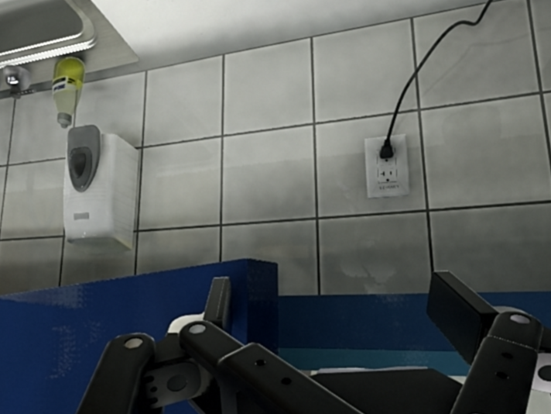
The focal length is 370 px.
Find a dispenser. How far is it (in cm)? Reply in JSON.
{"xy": [85, 149], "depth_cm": 76.5}
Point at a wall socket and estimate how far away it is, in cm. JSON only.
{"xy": [392, 176], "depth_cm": 69.3}
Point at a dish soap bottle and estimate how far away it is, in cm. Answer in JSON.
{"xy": [65, 81], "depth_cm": 83.3}
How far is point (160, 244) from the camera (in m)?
0.811
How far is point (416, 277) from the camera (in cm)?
66.1
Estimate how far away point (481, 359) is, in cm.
9.0
